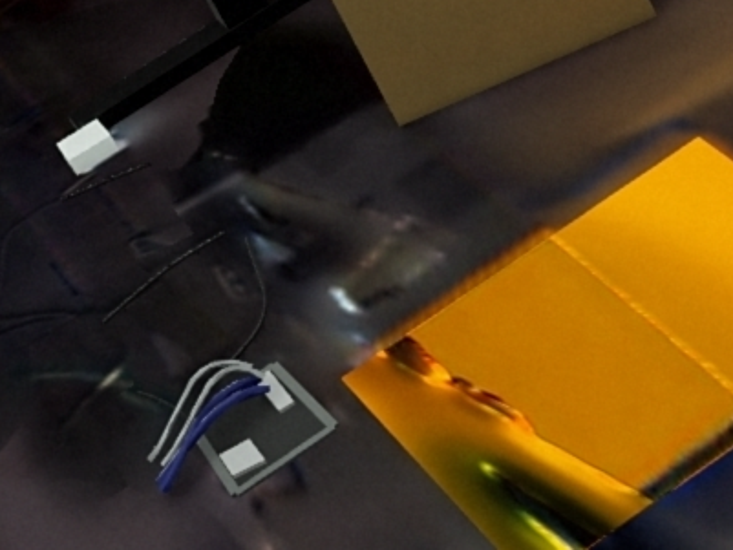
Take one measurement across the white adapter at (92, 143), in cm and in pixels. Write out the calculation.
Actual size ≈ 7.9 cm
Opposite edges: (66, 160), (108, 133)
Size in pixels = √((108 - 66)² + (160 - 133)²) = 50 px
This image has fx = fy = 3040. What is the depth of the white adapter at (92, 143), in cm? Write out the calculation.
Depth = focal length · actual size / size in pixels = 3040 · 7.9 / 50 = 480.3 cm
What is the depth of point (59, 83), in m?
5.12
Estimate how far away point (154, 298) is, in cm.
441.7
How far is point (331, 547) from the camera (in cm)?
375.8
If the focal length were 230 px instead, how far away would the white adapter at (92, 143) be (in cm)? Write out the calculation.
Depth = focal length · actual size / size in pixels = 230 · 7.9 / 50 = 36.3 cm
